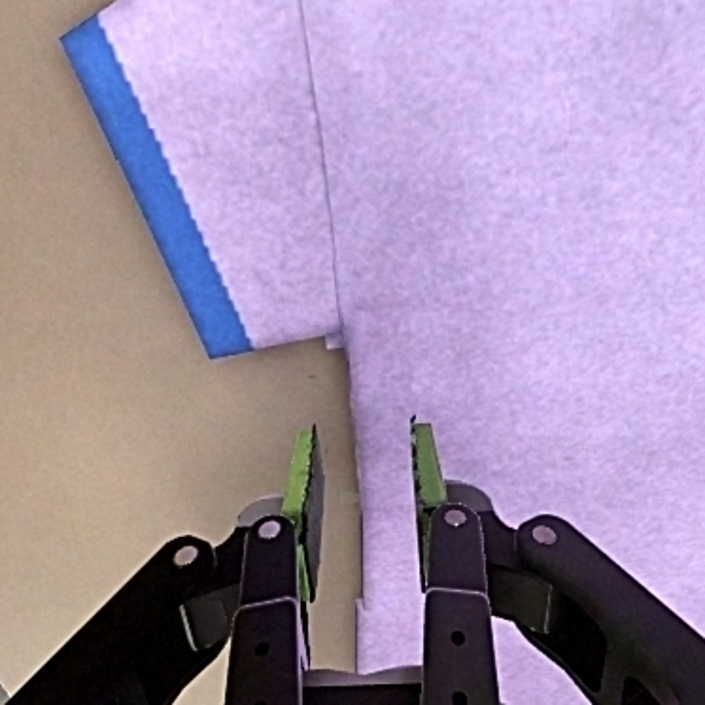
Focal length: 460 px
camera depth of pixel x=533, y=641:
10.9 cm.
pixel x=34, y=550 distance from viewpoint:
21.1 cm.
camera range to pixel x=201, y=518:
20.2 cm.
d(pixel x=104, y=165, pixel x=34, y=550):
17.2 cm.
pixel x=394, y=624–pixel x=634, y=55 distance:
23.6 cm.
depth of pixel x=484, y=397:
16.7 cm.
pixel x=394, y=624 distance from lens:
22.1 cm.
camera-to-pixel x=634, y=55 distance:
11.9 cm.
